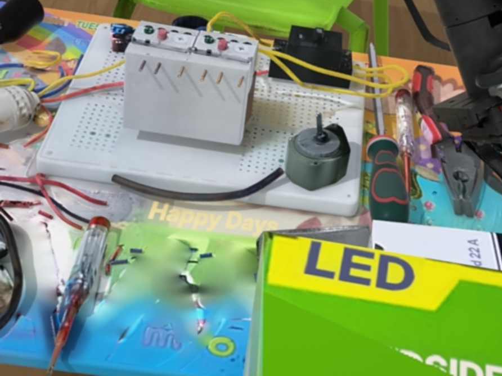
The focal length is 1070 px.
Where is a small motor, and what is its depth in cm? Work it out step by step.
Location: (327, 159)
Edges: (291, 181), (344, 132)
Apparent size = √((344 - 291)² + (181 - 132)²) = 72 px
Real size ≈ 5.8 cm
Distance = focal length · real size / apparent size = 1070 · 5.8 / 72 = 86.2 cm
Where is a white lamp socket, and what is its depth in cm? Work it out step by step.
Location: (14, 112)
Edges: (20, 88), (24, 126)
Apparent size = √((24 - 20)² + (126 - 88)²) = 38 px
Real size ≈ 3.1 cm
Distance = focal length · real size / apparent size = 1070 · 3.1 / 38 = 87.3 cm
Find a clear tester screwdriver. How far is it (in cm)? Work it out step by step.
Location: (93, 245)
Edges: (63, 292), (87, 300)
Apparent size = √((87 - 63)² + (300 - 292)²) = 25 px
Real size ≈ 1.6 cm
Distance = focal length · real size / apparent size = 1070 · 1.6 / 25 = 68.5 cm
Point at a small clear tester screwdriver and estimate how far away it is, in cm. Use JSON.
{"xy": [404, 128], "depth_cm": 88.4}
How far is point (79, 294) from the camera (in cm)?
69.6
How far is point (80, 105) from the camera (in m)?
0.854
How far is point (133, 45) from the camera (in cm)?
78.2
